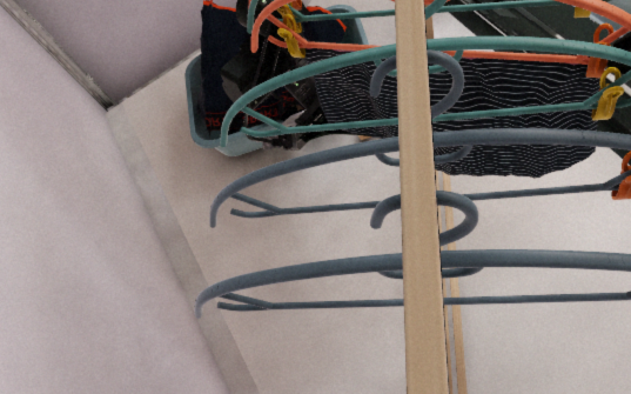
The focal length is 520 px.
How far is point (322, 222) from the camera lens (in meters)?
0.89

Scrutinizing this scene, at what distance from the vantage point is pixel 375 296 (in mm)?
809

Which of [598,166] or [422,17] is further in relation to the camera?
[598,166]

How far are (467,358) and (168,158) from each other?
0.68 meters

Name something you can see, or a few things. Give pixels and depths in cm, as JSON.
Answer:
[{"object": "yellow clip", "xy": [604, 105], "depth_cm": 40.6}, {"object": "wooden clothes rack", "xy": [430, 392], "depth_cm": 17.7}, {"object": "teal hanger", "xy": [564, 45], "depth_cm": 35.9}, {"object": "orange hanger", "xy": [630, 24], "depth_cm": 37.7}]

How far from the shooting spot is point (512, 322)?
2.423 feet

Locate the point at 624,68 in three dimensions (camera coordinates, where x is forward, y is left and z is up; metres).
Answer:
(0.407, -0.241, 0.100)

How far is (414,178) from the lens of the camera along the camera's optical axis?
8.53 inches

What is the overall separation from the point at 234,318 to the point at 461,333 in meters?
0.37

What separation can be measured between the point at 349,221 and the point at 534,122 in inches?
16.51

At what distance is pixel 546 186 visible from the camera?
0.82m

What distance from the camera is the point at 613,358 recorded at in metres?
0.69

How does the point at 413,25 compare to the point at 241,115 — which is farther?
the point at 241,115

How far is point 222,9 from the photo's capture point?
0.96 m

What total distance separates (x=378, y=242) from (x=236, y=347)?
0.936 ft

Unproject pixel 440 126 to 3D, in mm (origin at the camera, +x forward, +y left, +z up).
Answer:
(543, -129, 73)

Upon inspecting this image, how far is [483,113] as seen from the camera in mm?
431
